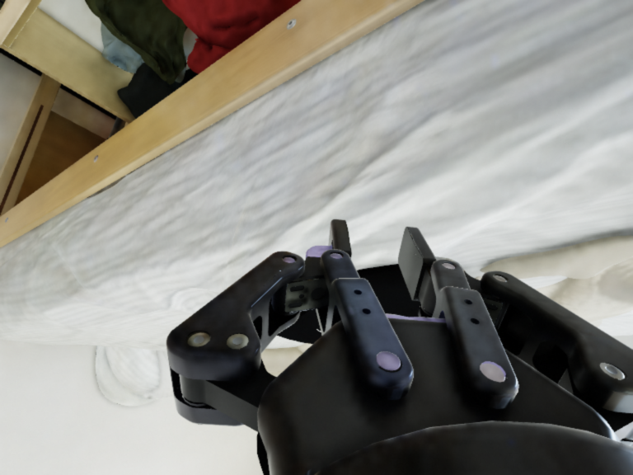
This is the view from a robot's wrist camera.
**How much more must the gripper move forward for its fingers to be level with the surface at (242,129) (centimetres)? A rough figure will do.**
30cm

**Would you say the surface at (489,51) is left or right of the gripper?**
Right

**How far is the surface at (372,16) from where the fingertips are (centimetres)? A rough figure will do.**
30cm

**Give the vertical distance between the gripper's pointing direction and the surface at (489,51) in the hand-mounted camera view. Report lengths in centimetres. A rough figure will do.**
10cm up

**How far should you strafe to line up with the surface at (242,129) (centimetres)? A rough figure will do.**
13cm left

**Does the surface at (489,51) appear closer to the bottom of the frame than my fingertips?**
No

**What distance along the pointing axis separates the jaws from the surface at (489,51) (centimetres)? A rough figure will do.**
16cm

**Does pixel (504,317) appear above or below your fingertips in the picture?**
Below

